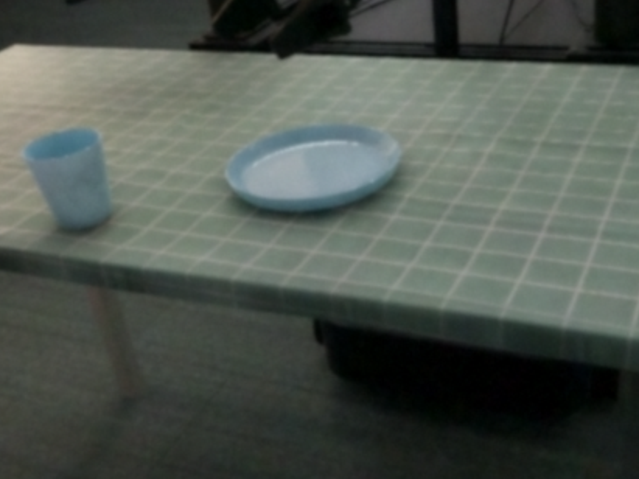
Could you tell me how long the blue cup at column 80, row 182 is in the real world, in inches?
4.1
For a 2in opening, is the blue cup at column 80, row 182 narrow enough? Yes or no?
no
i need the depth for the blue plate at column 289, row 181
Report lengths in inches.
33.1
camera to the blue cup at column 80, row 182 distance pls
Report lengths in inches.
30.5
